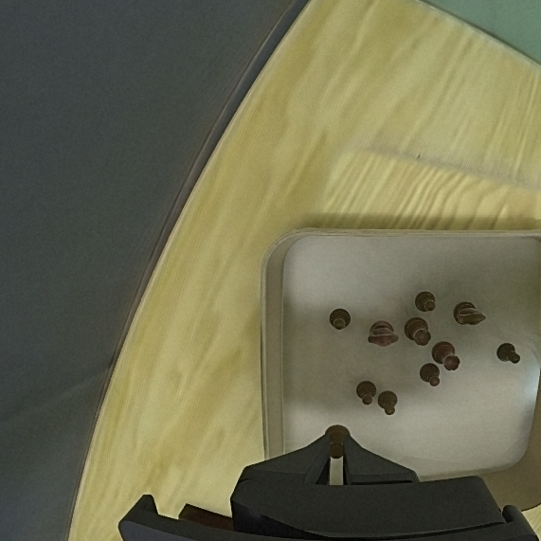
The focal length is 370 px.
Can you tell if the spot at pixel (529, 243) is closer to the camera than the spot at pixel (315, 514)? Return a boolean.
False
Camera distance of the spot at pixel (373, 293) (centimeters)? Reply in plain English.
In this image, the depth of the spot at pixel (373, 293) is roughly 22.5 cm.
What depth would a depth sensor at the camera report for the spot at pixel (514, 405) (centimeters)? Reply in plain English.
Along the camera's viewing axis, the spot at pixel (514, 405) is 21.3 cm out.
